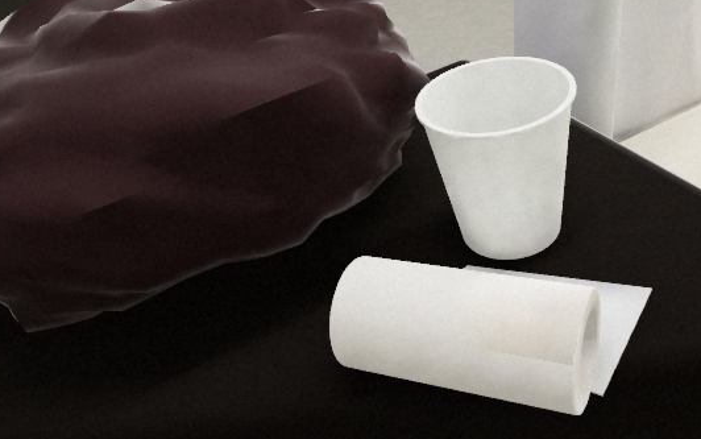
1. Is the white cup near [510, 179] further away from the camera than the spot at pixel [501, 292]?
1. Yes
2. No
1
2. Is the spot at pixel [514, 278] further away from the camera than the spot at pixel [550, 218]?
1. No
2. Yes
1
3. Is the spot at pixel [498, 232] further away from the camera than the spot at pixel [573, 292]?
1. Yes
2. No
1
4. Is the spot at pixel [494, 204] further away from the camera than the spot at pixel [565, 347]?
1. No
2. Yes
2
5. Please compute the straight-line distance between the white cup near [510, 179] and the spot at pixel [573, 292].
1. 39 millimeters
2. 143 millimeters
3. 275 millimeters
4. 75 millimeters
4
